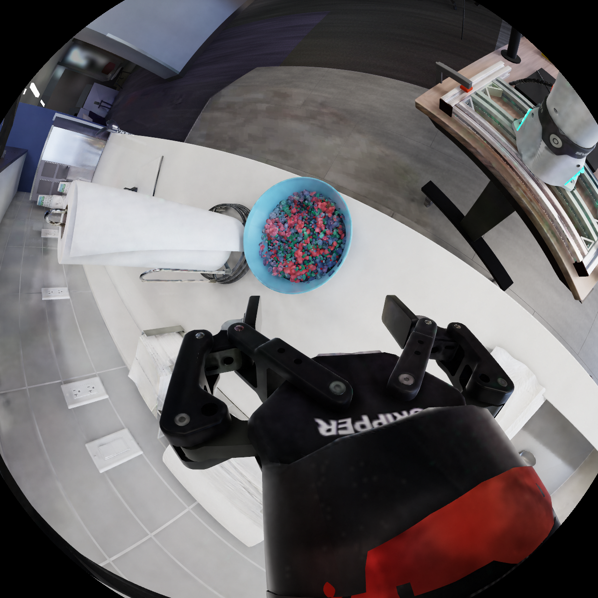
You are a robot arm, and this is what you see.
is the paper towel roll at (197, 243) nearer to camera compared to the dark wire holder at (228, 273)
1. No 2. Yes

2.

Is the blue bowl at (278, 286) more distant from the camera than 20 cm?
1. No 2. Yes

2.

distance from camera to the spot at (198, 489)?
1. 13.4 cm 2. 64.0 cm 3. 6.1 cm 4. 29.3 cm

4.

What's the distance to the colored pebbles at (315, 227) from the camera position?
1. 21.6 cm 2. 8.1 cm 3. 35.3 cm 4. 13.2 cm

3.

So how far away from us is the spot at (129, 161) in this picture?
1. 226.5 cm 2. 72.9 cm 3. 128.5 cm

2.

